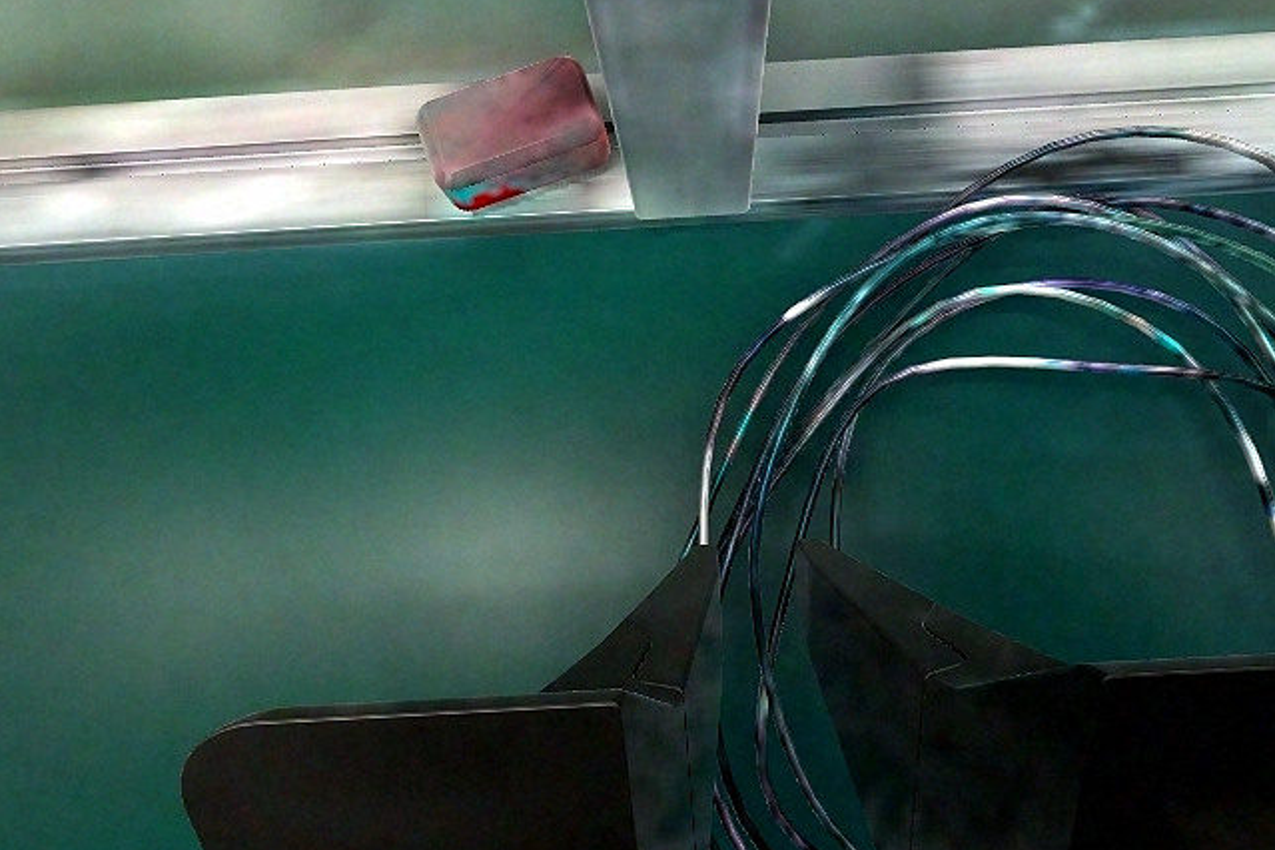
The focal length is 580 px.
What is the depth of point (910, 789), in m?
0.064
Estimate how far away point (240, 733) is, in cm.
3.6
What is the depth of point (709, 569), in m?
0.093
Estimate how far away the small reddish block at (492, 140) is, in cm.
13.1
